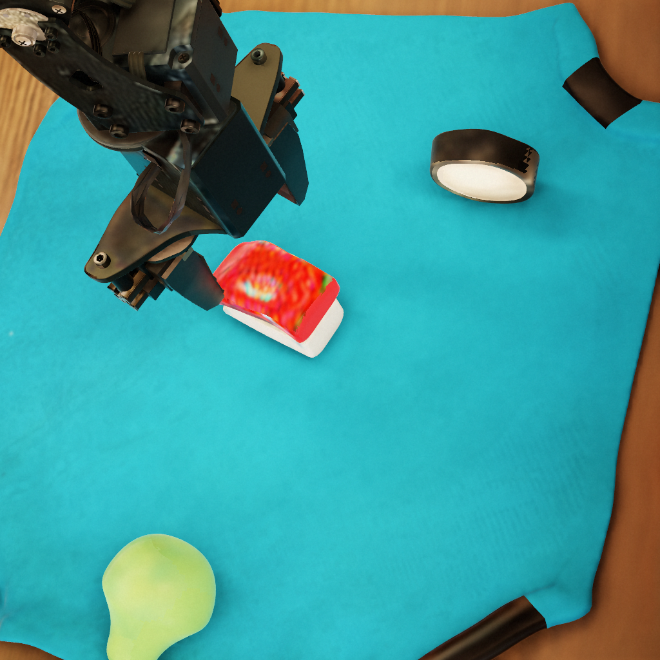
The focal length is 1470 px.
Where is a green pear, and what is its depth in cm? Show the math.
Position in the image: (164, 608)
Opposite edges: (155, 533), (163, 652)
Size in pixels = √((163 − 155)² + (652 − 533)²) = 119 px
Actual size ≈ 4.4 cm
Depth = focal length × actual size ÷ size in pixels = 1470 × 4.4 ÷ 119 = 54.4 cm
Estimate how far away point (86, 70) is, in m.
0.42
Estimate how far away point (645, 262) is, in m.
0.56
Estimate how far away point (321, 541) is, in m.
0.56
